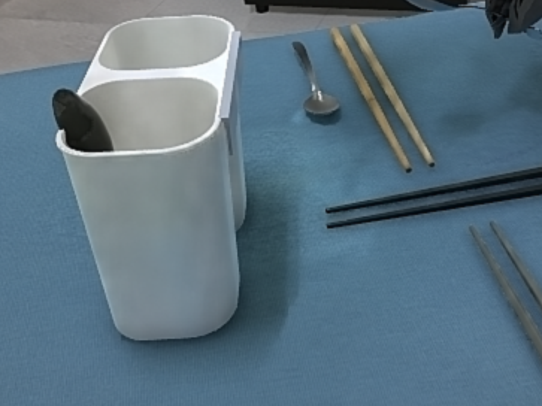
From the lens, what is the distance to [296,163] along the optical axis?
56.0 centimetres

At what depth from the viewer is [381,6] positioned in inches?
78.22

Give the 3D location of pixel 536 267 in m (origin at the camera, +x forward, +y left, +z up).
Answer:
(0.449, -0.151, -0.036)

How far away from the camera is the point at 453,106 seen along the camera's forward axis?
23.75 inches

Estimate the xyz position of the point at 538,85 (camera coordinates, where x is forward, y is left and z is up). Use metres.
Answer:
(0.617, -0.213, 0.094)

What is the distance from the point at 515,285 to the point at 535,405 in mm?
81

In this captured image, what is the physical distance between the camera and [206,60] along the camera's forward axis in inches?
19.45

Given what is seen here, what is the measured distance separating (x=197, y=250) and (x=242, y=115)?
0.817 ft

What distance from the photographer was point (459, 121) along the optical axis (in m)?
0.585

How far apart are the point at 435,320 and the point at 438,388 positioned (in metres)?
0.046

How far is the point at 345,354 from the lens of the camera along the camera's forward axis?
16.23 inches

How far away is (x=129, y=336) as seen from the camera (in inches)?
17.03

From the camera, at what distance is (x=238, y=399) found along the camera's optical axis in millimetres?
396

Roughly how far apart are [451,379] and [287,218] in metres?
0.160
